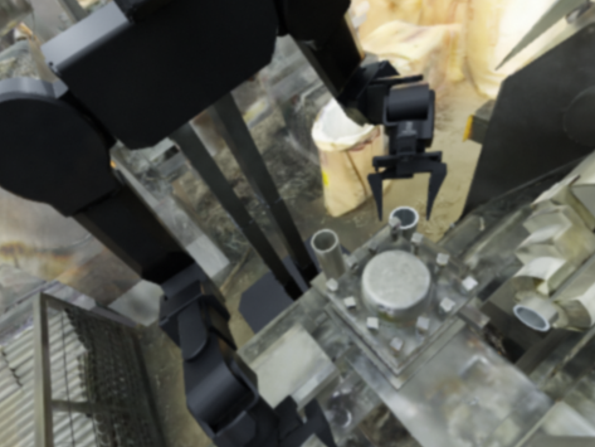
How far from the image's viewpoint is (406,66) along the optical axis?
1.96 metres

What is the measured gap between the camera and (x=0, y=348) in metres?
1.33

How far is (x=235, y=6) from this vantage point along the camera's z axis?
391 millimetres

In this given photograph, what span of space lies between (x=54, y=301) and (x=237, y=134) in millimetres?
1343

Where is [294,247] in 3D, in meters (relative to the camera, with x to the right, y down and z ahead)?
(-0.004, 0.096, 0.933)

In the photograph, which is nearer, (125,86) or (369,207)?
(125,86)

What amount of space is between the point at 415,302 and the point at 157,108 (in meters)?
0.40

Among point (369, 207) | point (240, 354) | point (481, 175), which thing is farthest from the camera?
point (369, 207)

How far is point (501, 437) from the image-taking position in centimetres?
37.1

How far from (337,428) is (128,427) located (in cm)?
117.2

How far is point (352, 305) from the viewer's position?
38.0cm

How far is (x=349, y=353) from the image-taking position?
49.5 cm

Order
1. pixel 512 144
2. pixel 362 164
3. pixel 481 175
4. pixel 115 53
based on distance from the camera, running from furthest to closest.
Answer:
1. pixel 362 164
2. pixel 481 175
3. pixel 512 144
4. pixel 115 53

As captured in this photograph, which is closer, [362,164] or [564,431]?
[564,431]

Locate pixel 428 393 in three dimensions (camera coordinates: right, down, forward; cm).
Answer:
(21.1, 27.9, 42.5)

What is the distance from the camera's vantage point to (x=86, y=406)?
1062 millimetres

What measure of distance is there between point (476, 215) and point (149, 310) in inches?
69.96

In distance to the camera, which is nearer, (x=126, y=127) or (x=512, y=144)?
(x=126, y=127)

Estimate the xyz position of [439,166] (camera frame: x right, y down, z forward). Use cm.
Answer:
(21.4, -7.4, 44.8)

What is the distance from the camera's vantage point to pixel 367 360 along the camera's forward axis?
47.9 centimetres

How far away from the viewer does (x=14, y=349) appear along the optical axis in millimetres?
1285

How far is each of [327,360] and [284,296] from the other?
954 mm

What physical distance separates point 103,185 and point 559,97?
29.19 inches
